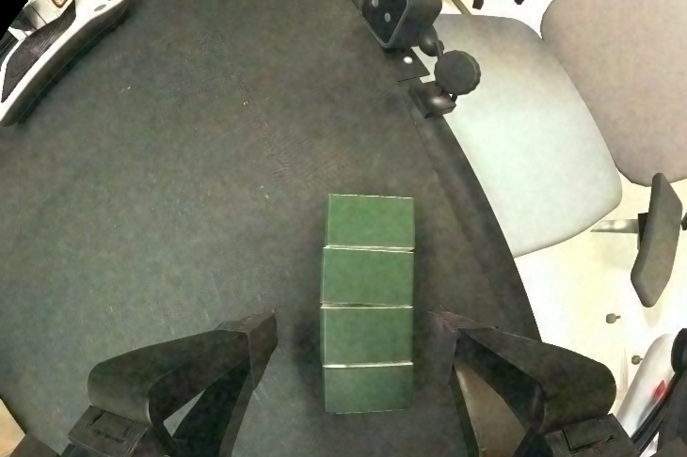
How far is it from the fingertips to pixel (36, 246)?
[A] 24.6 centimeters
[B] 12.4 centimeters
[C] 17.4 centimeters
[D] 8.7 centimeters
A
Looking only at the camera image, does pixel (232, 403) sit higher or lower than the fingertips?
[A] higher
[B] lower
B
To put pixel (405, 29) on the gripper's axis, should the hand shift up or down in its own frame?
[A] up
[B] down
A
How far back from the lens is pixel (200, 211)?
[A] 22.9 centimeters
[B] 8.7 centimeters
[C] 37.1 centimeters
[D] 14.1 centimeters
D
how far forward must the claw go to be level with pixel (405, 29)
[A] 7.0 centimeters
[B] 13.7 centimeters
A
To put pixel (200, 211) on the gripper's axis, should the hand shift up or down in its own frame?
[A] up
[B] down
A
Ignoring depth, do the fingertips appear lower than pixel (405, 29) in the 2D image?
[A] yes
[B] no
A
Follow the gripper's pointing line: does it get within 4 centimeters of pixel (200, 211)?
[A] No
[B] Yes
A
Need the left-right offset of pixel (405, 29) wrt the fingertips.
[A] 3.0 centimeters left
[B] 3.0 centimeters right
B
